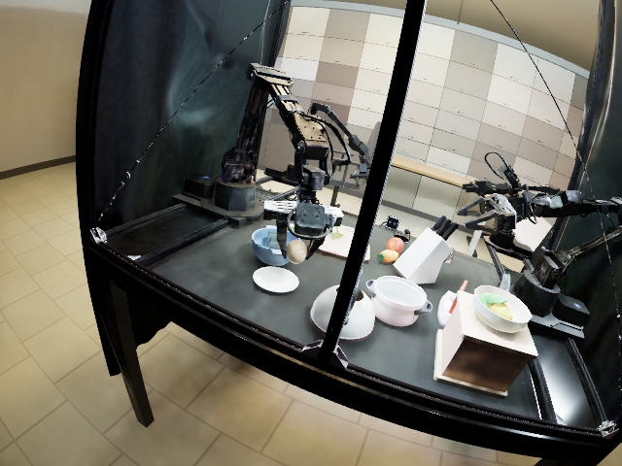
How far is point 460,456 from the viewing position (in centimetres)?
100.5

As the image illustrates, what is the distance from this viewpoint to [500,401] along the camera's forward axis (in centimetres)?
43.2

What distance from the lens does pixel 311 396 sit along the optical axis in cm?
125.4

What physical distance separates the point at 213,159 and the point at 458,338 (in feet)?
3.18

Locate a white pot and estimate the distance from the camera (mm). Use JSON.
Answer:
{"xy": [385, 294], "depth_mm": 687}

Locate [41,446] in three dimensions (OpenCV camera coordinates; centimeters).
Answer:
(-97.5, 77.1, 64.9)

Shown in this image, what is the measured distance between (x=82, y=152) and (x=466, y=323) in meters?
0.83

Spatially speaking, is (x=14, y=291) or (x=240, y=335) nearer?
(x=240, y=335)

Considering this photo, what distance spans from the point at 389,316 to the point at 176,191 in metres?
0.81

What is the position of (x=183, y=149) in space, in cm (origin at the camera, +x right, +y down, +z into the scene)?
(-41.1, -27.0, 93.3)

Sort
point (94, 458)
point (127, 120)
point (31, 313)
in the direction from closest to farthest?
point (127, 120), point (94, 458), point (31, 313)

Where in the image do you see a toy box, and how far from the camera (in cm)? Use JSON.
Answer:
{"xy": [468, 362], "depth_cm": 44.6}

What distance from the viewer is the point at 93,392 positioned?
96.1 centimetres

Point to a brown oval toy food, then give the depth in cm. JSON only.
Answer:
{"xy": [293, 251], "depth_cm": 61.5}

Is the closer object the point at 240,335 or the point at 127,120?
the point at 240,335

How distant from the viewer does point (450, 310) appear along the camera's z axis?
627 millimetres

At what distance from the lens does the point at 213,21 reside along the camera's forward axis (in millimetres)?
761

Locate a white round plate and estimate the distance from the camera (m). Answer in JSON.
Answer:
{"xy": [270, 282], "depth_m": 0.666}

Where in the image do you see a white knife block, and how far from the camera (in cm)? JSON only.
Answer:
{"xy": [425, 268], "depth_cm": 76.2}

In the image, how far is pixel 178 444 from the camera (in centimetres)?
89.7

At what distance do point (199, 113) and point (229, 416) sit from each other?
113.6 centimetres

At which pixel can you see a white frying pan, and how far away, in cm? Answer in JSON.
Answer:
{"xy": [498, 322], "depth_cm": 42.8}

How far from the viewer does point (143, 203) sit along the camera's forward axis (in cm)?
83.0
